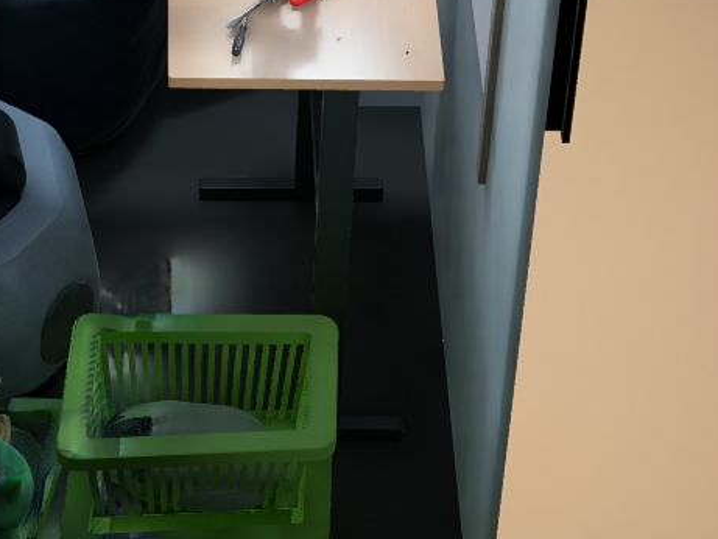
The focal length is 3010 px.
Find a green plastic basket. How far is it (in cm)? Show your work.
Location: (83, 404)
Edges: (59, 426), (336, 426)
Size in pixels = 336 - 59 = 277 px
Physical size ~ 38.3 cm
Depth = focal length * physical size / size in pixels = 3010 * 38.3 / 277 = 416.2 cm
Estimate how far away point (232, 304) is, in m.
4.894
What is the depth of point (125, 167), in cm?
512.4
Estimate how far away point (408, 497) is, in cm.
460.6
